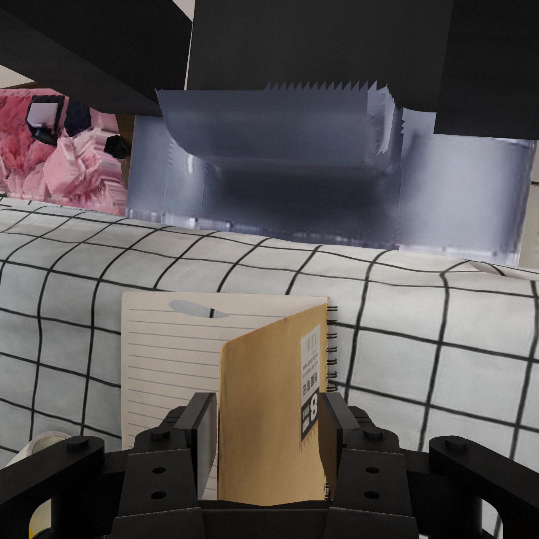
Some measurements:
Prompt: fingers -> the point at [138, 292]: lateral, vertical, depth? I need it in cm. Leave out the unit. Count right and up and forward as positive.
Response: (-9.2, 3.4, 16.7)

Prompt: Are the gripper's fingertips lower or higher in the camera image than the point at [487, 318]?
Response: lower

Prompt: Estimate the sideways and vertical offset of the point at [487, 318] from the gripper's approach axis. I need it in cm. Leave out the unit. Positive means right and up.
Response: (12.4, 2.3)

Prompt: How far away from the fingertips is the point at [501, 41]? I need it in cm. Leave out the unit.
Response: 31.6

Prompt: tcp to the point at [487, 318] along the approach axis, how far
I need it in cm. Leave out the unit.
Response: 10.6

